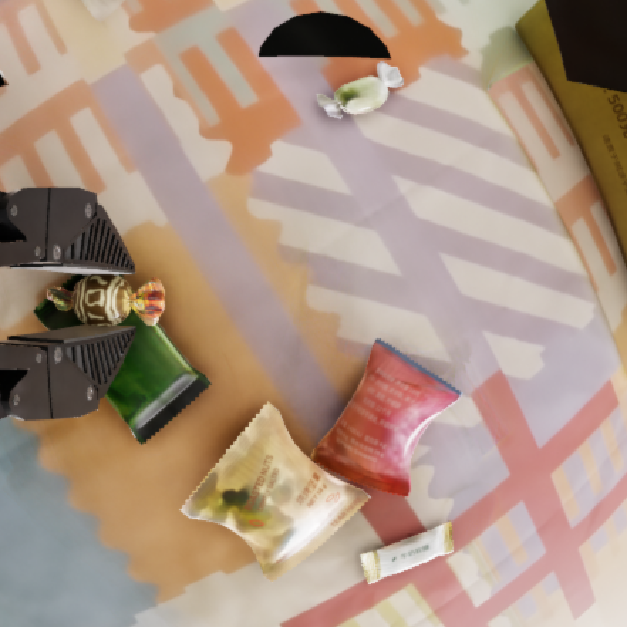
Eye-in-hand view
is the camera less than 30 cm away from the beige snack bag at pixel (248,491)
a: No
b: Yes
b
Is the pink snack bag at pixel (395,421) in front of the spot at pixel (350,388), as seen from the camera?
a: Yes
b: No
a
How far from the pink snack bag at pixel (395,421) is the twist wrapped candy at pixel (358,98)?
a: 7.6 cm
b: 16.1 cm
c: 3.6 cm
b
